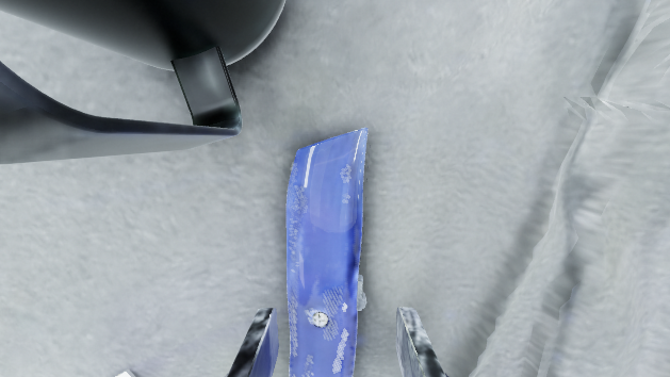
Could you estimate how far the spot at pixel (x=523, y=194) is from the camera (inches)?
4.6
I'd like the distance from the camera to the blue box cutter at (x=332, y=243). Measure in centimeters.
10.6
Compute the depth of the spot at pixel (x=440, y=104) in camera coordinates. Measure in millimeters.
111
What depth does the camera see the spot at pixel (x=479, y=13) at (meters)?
0.096
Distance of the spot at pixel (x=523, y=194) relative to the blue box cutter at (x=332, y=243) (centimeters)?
9.0
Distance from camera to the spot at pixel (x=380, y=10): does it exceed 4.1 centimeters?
Yes.
